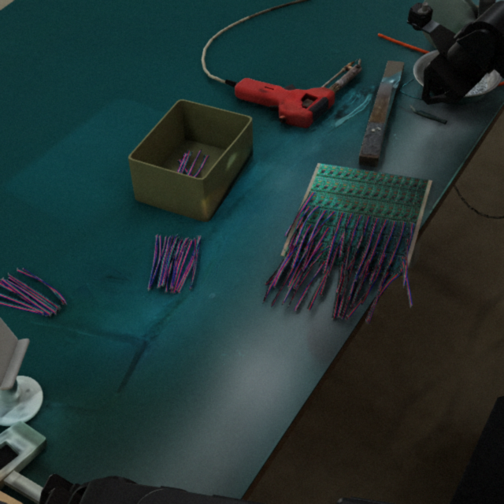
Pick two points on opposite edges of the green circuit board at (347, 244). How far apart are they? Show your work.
True size ≈ 16.6 cm
Edge pixels: (288, 235), (411, 254)
Size in the image = √((411 − 288)² + (254 − 235)²) = 124 px
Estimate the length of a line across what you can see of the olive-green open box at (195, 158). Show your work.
True size ≈ 15.3 cm
Edge pixels: (140, 142), (242, 173)
Size in the image = √((242 − 140)² + (173 − 142)²) = 107 px
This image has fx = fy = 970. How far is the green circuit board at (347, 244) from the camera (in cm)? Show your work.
Depth = focal length × true size ÷ size in the image = 970 × 16.6 ÷ 124 = 129.9 cm
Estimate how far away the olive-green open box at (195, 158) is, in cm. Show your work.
Depth = focal length × true size ÷ size in the image = 970 × 15.3 ÷ 107 = 138.7 cm
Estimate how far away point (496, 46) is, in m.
1.260
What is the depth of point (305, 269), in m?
1.246
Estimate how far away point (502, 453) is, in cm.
164.4
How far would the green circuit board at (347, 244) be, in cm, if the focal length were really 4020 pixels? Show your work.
Depth = focal length × true size ÷ size in the image = 4020 × 16.6 ÷ 124 = 538.2 cm
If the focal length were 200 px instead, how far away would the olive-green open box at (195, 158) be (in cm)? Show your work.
Depth = focal length × true size ÷ size in the image = 200 × 15.3 ÷ 107 = 28.6 cm
